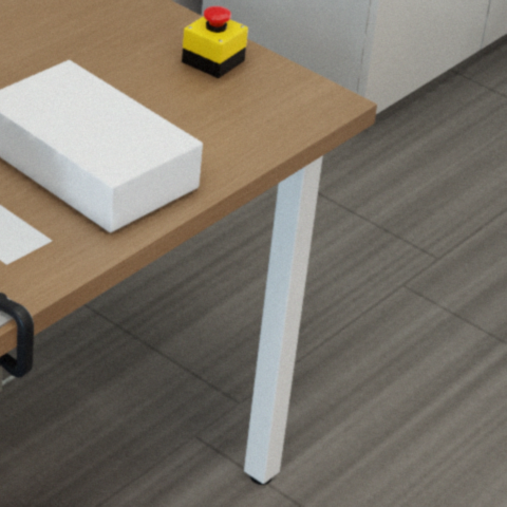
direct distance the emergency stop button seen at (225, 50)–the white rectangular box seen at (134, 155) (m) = 0.35
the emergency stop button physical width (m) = 0.09
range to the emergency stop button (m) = 2.62
